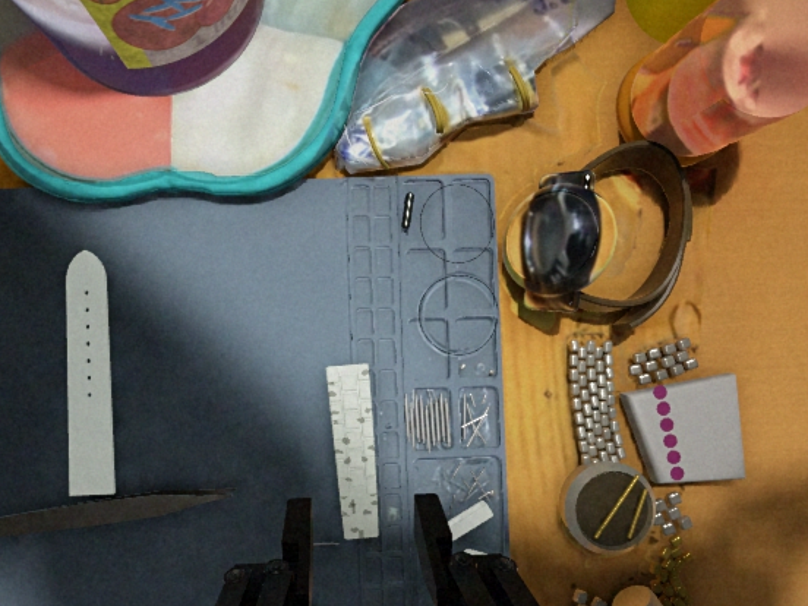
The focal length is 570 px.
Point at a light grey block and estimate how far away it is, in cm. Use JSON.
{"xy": [694, 447], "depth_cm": 23.1}
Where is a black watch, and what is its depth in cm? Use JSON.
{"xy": [580, 236], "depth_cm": 21.3}
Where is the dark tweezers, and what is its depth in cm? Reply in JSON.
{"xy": [133, 508], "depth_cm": 22.8}
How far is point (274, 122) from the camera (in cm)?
23.0
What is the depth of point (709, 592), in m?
0.241
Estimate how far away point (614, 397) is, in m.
0.236
